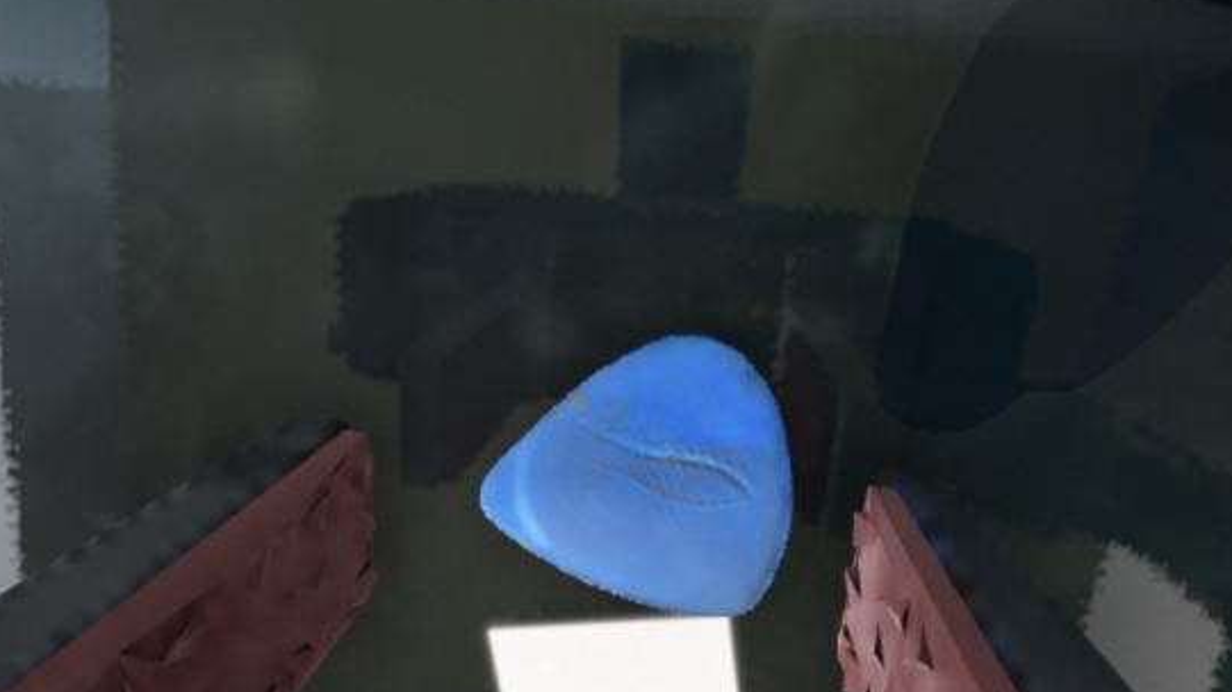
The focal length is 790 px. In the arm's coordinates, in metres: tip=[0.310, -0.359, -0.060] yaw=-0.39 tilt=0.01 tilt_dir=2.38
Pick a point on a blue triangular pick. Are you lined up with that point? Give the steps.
Blue triangular pick: pixel (650, 513)
Spot straight below the gripper: (616, 496)
Gap right in the picture ≈ 0.004 m
Gap up in the picture ≈ -0.002 m
Picture right, in the arm's axes = (cos(yaw), sin(yaw)) = (cos(-0.39), sin(-0.39)) = (0.925, -0.380)
Picture up, in the arm's axes = (-sin(yaw), cos(yaw)) = (0.380, 0.925)
Move = gap right × picture right + gap up × picture up = 0.004 × (0.925, -0.380) + (-0.002) × (0.380, 0.925) = (0.003, -0.003) m
Goal = tip + move = (0.310, -0.359) + (0.003, -0.003) = (0.313, -0.362) m
Distance to move = √(0.003² + (-0.003)²) = 0.004 m
Lined up (within 0.02 m)? 0.004 < 0.02, so yes
